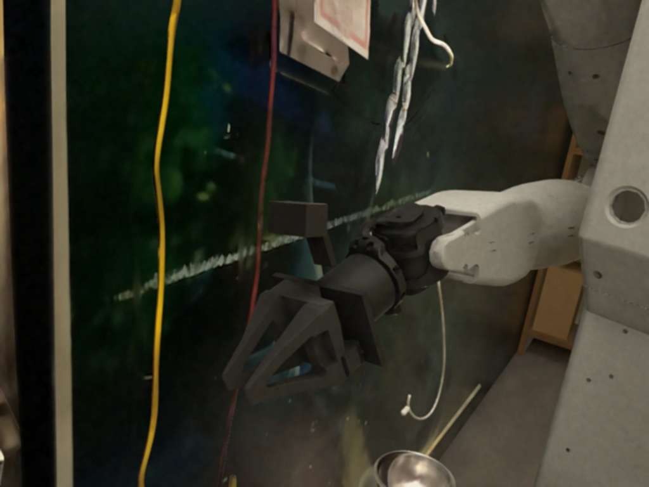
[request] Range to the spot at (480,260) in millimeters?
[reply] 560mm
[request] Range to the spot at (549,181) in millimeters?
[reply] 711mm
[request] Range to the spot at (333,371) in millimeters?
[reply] 453mm
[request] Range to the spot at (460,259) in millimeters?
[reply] 539mm
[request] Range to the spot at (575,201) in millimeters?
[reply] 685mm
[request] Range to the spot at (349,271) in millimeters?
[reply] 491mm
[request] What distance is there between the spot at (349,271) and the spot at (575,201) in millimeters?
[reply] 336mm
